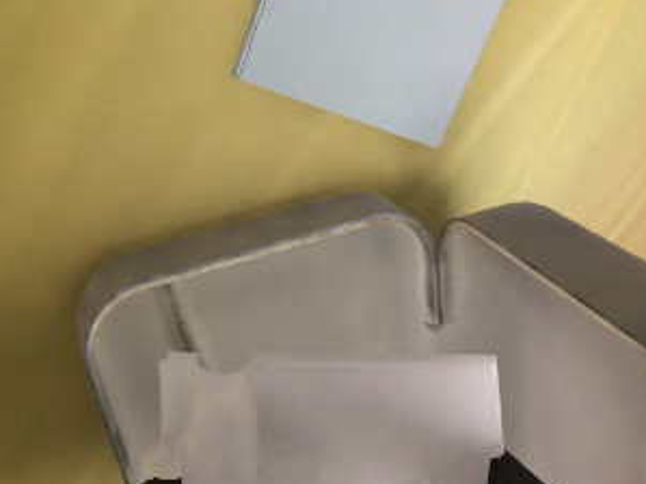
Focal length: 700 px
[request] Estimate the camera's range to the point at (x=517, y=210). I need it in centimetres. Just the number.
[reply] 11.4
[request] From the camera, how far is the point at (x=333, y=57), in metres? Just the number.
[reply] 0.121
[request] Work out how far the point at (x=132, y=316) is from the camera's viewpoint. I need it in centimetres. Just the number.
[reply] 12.7
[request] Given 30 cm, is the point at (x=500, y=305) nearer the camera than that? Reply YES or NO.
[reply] YES
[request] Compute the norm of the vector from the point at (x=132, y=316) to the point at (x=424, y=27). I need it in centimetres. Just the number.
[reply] 7.3
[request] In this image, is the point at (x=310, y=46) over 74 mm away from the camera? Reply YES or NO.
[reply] YES
